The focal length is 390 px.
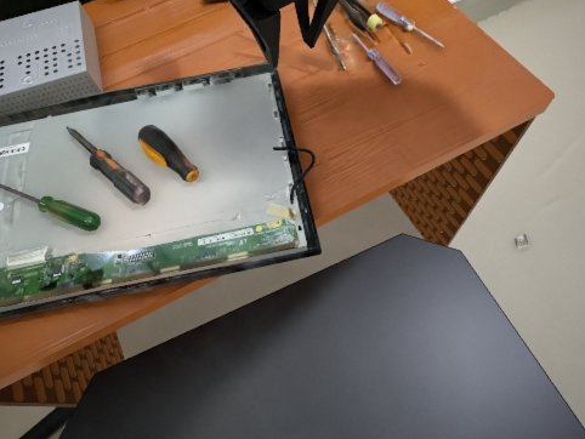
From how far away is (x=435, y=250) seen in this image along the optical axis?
574mm

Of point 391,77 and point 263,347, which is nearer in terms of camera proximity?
point 391,77

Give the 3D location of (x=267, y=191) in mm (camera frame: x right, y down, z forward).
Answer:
(-23, -27, 369)

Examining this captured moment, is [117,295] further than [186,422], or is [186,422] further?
[186,422]

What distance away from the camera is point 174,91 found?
428 millimetres

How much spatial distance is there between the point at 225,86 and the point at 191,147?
8.4 centimetres

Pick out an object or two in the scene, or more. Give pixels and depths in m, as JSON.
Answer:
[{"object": "green circuit board", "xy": [174, 252], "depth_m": 0.349}]

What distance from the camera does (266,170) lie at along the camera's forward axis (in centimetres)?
37.9

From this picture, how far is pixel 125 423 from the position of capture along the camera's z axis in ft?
1.683

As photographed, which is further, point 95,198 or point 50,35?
point 50,35

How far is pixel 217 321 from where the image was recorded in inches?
22.03

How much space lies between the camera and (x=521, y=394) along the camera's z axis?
48.1 centimetres

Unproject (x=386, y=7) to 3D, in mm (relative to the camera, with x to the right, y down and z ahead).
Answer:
(115, -257, 476)

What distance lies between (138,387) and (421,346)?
38.2cm

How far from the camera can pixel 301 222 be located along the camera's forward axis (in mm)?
351

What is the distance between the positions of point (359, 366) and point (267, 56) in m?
0.393

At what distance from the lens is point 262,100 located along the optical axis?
419 millimetres

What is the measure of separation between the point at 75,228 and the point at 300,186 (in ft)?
0.705
